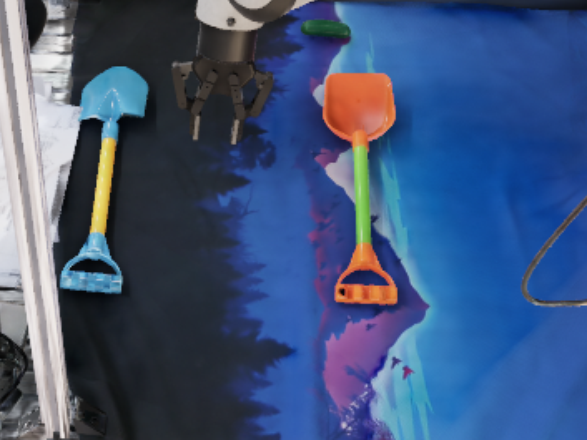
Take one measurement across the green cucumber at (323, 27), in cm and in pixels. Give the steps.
Physical size ≈ 7.5 cm
Endpoints: (301, 26), (350, 30)
Apparent size = √((350 − 301)² + (30 − 26)²) = 49 px
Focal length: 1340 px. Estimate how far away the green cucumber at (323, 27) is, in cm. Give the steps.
Distance from the camera = focal length × physical size / apparent size = 1340 × 7.5 / 49 = 205.1 cm
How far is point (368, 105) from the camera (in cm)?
192.3
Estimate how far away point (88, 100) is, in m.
1.92
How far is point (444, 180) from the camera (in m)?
1.86
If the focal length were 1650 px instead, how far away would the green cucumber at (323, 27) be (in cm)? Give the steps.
Distance from the camera = focal length × physical size / apparent size = 1650 × 7.5 / 49 = 252.6 cm
